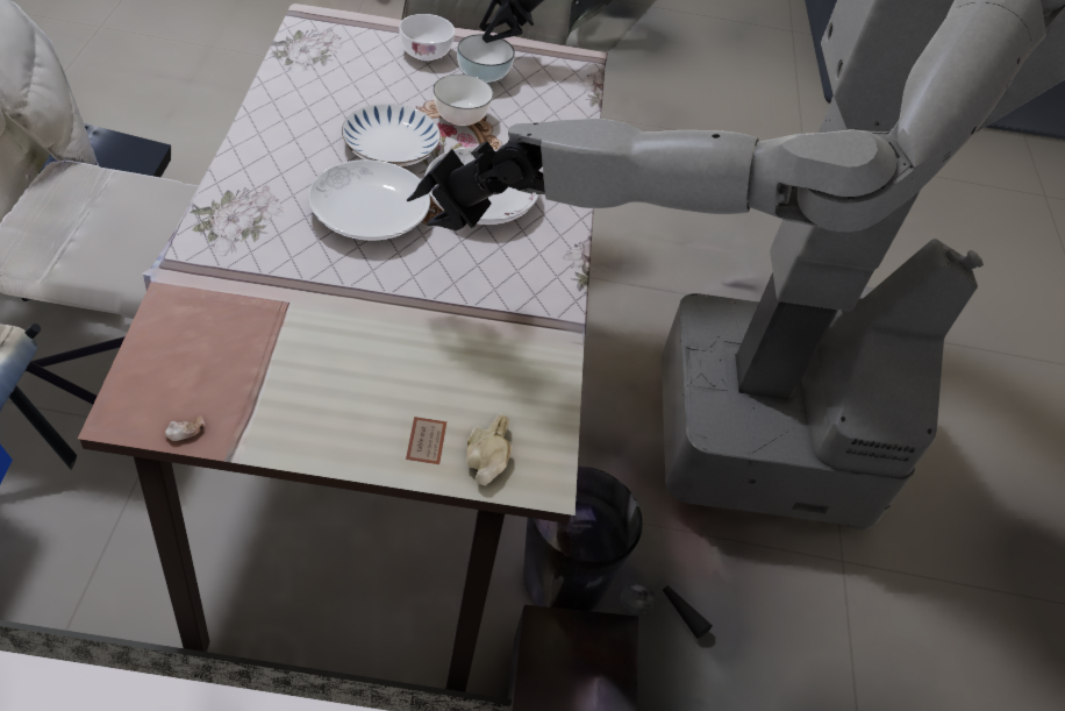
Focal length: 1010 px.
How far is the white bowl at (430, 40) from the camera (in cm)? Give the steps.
Real span ≈ 11.2 cm
Edges: (399, 37), (454, 37)
Apparent span = 454 − 399 = 55 px
Depth = focal length × real span ÷ apparent span = 1010 × 11.2 ÷ 55 = 205.7 cm
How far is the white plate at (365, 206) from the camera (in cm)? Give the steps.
Real span ≈ 21.0 cm
Edges: (308, 199), (429, 199)
Apparent span = 429 − 308 = 121 px
Depth = focal length × real span ÷ apparent span = 1010 × 21.0 ÷ 121 = 175.3 cm
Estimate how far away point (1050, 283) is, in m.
3.016
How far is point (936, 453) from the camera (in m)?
2.533
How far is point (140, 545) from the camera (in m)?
2.143
